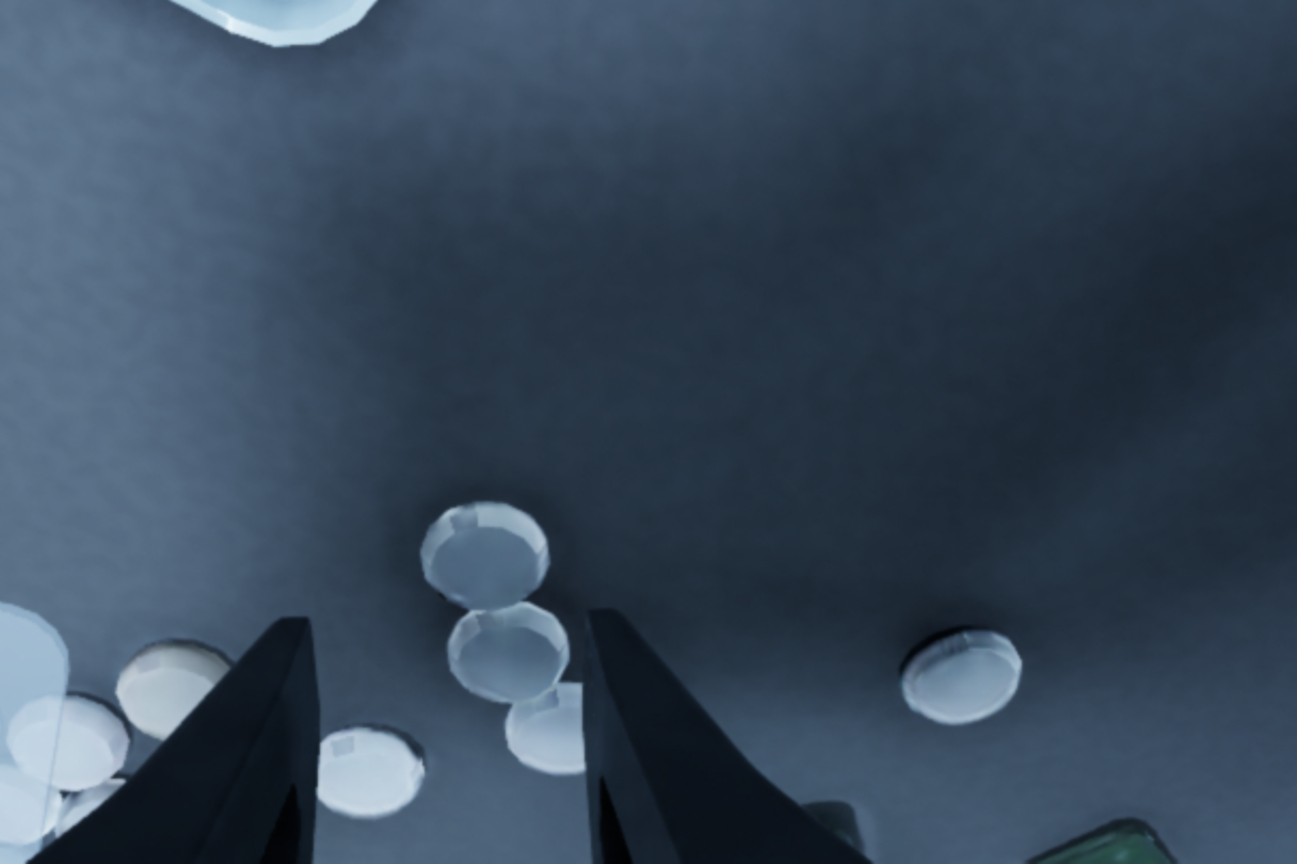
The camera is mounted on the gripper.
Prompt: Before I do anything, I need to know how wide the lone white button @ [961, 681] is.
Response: 1.3 cm

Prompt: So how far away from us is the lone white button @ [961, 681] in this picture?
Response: 14.0 cm

